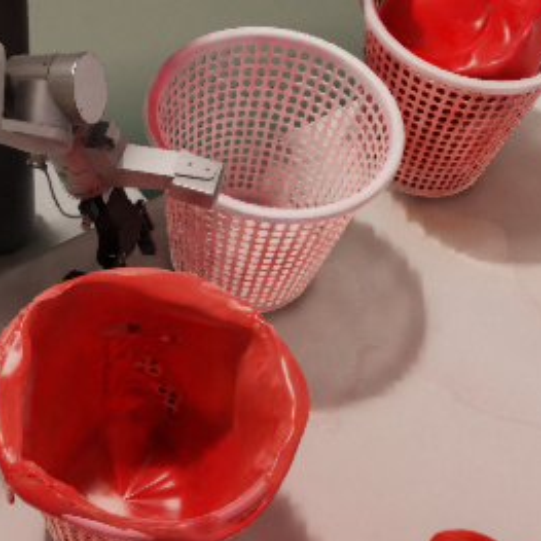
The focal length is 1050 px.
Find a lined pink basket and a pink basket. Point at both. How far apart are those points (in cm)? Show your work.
Lined pink basket: at (75, 412), depth ≈ 118.3 cm
Pink basket: at (212, 243), depth ≈ 124.2 cm
Gap in the image plane ≈ 25.0 cm
Depth gap = 124.2 - 118.3 = 5.9 cm
Distance = √(gap in the image plane² + depth gap²) = √(25.0² + 5.9²) = 25.7 cm
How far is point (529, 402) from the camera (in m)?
1.364
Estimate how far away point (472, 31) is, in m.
1.356
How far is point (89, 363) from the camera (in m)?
1.147
